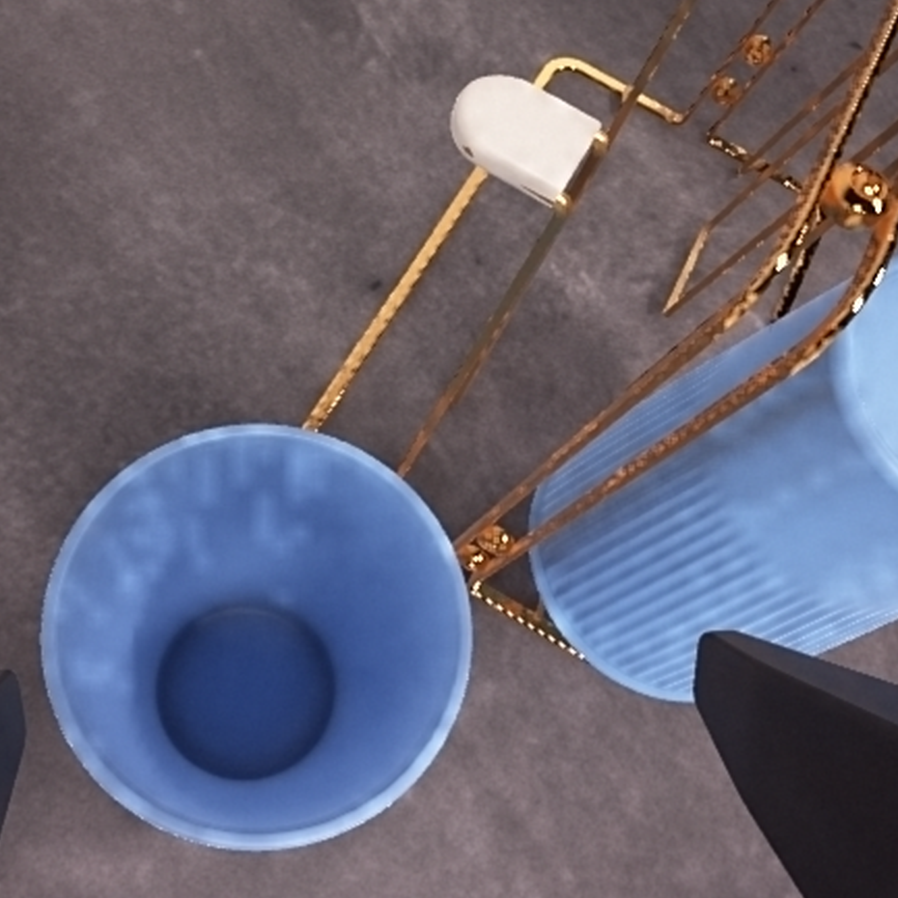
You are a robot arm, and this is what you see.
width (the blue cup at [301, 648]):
83 mm.
